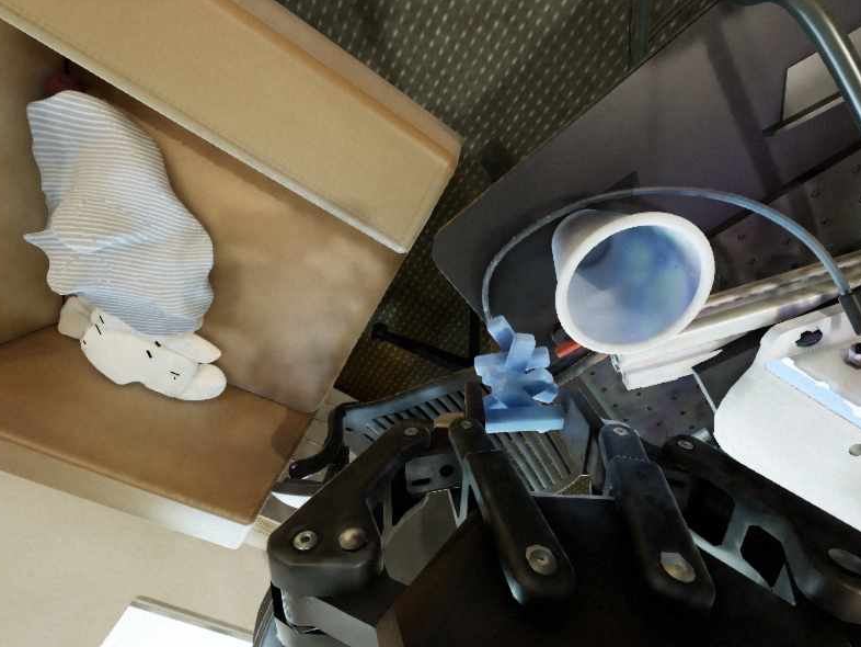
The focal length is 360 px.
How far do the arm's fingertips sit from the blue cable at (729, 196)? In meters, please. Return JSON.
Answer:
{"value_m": 0.191}
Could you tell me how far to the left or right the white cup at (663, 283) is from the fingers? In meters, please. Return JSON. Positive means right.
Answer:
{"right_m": 0.106}
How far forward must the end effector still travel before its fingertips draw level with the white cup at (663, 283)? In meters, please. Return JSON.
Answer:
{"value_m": 0.090}
